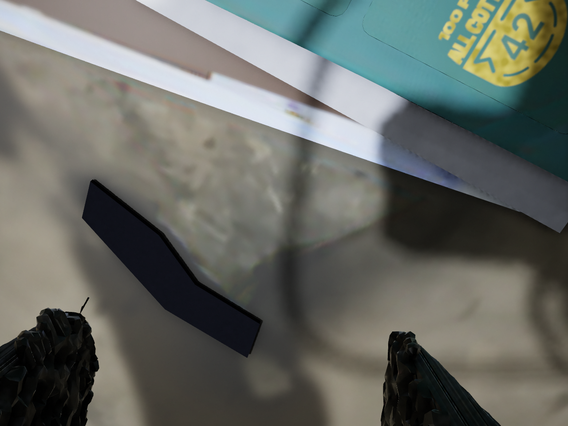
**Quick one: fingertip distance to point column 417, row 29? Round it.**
14 centimetres.

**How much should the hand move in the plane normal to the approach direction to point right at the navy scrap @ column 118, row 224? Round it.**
Left: 7 centimetres, down: 8 centimetres.

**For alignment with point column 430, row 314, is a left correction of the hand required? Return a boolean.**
False

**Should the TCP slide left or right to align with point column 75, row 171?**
Left.

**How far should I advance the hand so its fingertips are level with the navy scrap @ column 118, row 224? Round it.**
16 centimetres.

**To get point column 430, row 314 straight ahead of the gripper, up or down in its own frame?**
Down.

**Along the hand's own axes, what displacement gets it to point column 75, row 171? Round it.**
Left: 9 centimetres, down: 5 centimetres, forward: 17 centimetres.

